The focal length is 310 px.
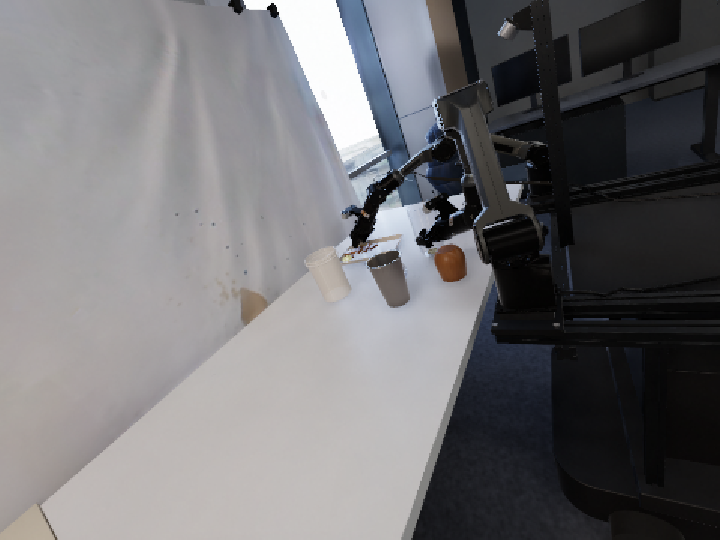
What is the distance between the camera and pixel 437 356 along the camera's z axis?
581 millimetres

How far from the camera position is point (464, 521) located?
37.86 inches

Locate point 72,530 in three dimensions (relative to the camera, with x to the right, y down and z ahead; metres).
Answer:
(-0.491, 0.446, 0.530)

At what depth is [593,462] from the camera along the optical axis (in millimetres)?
826

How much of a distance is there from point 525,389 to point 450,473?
1.506 feet

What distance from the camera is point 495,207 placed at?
1.711 ft

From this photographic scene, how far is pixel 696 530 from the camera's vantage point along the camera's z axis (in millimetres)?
706

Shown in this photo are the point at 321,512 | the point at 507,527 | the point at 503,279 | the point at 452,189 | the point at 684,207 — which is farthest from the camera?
the point at 452,189

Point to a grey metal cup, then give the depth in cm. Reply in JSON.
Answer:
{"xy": [384, 261], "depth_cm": 80.0}

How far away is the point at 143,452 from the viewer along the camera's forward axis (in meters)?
0.64

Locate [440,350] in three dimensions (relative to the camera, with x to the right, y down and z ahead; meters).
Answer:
(0.152, 0.152, 0.592)

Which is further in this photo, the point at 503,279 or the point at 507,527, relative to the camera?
the point at 507,527

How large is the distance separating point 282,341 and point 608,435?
36.71 inches

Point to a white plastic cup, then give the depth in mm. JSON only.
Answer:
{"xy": [321, 263], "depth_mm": 870}

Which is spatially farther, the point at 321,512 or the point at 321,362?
the point at 321,362

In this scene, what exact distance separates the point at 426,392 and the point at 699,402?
592 mm

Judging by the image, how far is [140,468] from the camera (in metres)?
0.60

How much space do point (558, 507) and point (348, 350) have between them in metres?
0.82

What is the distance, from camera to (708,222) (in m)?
0.66

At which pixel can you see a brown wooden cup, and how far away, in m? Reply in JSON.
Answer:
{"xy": [455, 269], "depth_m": 0.766}
